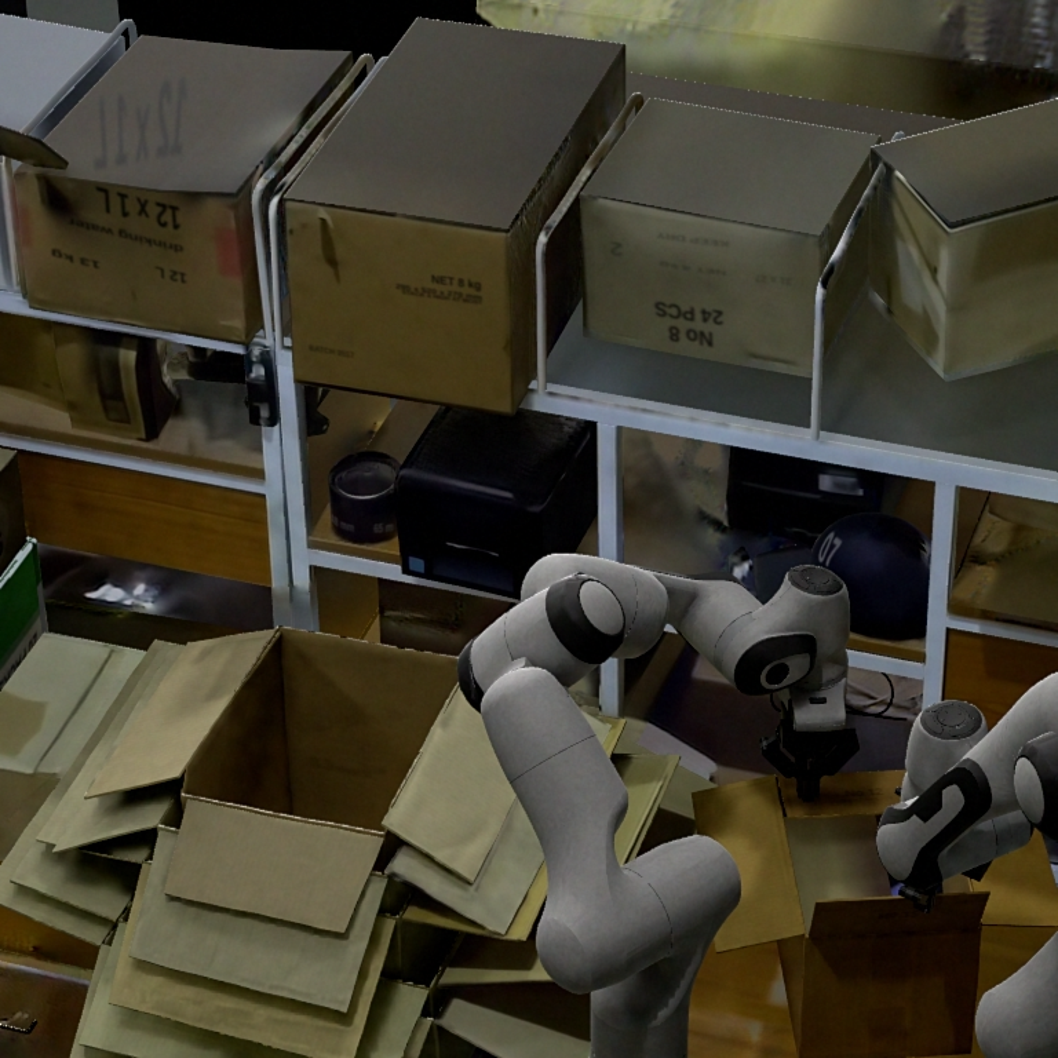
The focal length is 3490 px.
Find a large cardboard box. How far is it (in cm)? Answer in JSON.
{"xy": [267, 780], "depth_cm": 454.7}
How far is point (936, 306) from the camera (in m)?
4.43
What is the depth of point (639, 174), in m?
4.47
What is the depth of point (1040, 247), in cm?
439.7
